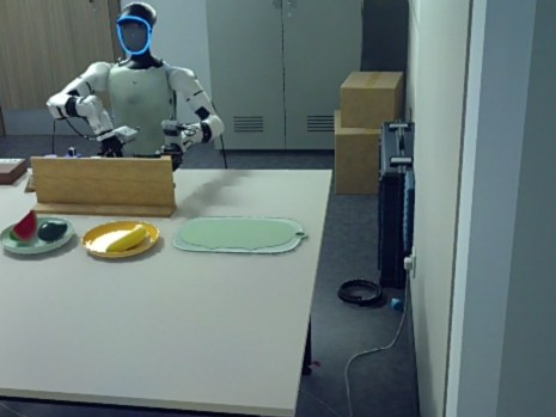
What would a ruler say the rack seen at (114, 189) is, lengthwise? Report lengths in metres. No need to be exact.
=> 0.4 m.
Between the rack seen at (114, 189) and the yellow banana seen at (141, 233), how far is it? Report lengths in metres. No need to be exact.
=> 0.3 m.
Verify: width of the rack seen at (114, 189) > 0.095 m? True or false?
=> True.
